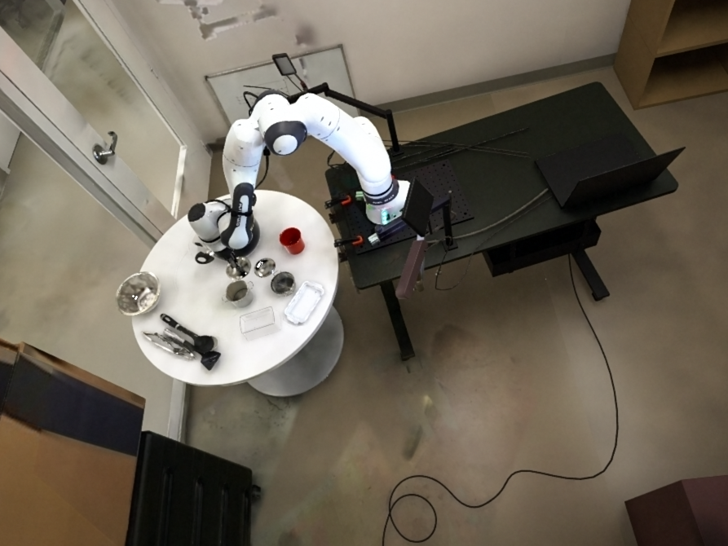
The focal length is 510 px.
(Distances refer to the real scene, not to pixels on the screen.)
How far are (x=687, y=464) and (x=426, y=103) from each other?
2453 millimetres

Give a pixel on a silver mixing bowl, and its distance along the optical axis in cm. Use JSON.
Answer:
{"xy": [141, 299], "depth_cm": 216.5}

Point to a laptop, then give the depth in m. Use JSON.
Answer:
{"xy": [603, 168], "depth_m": 1.865}

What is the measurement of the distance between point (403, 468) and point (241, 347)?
3.141ft

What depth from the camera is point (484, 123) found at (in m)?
2.11

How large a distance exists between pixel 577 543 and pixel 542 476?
269mm

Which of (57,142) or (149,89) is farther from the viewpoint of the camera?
(149,89)

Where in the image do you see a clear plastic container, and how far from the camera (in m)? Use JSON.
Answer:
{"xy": [252, 328], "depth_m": 1.915}

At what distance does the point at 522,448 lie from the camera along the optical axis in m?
2.26

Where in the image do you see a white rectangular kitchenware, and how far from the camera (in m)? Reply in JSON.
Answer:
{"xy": [301, 302], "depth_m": 1.996}

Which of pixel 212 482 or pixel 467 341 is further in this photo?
pixel 467 341

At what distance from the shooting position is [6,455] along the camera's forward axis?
1147 mm

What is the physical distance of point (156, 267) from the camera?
7.332 ft

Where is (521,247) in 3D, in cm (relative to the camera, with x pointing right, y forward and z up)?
(65.4, 211.9, 10.7)

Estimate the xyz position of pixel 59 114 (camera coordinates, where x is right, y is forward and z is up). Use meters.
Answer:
(-1.238, 2.054, 0.644)

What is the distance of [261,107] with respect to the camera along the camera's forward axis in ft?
4.72

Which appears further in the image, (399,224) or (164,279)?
(164,279)

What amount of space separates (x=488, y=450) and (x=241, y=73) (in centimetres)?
247.4

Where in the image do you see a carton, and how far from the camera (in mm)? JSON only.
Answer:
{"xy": [87, 481], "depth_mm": 1381}

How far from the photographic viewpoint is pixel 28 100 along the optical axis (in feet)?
6.23

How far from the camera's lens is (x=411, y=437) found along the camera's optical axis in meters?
2.38

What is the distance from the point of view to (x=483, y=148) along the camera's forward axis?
2046mm
